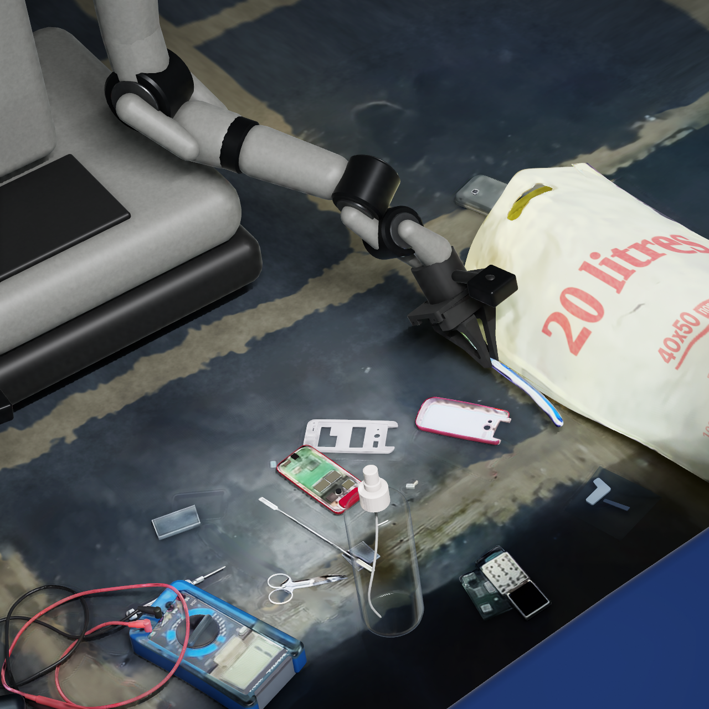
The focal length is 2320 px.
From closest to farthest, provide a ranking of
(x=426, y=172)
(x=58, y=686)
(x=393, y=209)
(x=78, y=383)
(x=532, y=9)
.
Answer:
(x=58, y=686) → (x=393, y=209) → (x=78, y=383) → (x=426, y=172) → (x=532, y=9)

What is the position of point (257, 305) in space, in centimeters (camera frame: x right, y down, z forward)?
(-12.1, -6.1, 287.7)

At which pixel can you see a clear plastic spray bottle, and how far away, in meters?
(381, 539), 2.363 meters

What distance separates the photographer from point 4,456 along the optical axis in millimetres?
2729

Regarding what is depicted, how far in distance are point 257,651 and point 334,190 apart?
1.776 feet

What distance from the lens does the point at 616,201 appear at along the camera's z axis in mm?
2827

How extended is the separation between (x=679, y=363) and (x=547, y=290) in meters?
0.185

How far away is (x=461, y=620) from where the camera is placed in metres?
2.482

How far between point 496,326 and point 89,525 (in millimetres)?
530

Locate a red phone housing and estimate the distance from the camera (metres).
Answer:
(322,477), 2.640 metres

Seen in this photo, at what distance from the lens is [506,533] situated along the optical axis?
100.97 inches

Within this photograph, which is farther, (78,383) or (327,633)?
(78,383)

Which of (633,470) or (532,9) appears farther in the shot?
(532,9)

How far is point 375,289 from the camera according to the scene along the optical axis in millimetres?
2876

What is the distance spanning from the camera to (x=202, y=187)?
275.1 cm

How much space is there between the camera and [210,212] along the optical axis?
2.744m

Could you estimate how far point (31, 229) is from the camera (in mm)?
2713

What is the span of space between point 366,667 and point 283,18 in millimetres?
1190

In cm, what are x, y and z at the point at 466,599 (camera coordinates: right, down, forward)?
(12.1, 26.4, 250.2)
